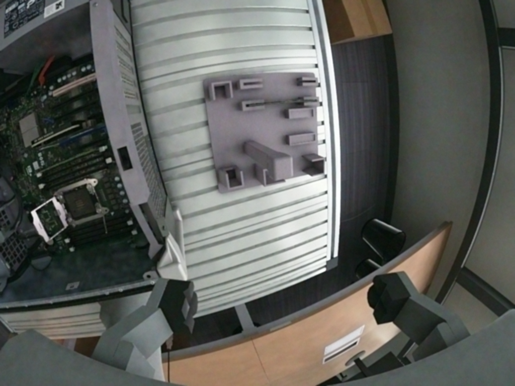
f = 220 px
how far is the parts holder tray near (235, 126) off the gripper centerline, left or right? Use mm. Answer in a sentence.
The left-right offset of the parts holder tray with respect to the end effector is 52mm left.
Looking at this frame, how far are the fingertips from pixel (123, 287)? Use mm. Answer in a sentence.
The distance from the fingertips to pixel (123, 287) is 252mm.
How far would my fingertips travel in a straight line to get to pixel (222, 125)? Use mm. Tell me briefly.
Distance from the fingertips to pixel (222, 125): 330mm.
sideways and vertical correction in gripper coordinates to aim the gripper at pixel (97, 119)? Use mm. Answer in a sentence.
The alignment correction needed for pixel (97, 119) in the gripper's frame is 268mm left and 64mm up.
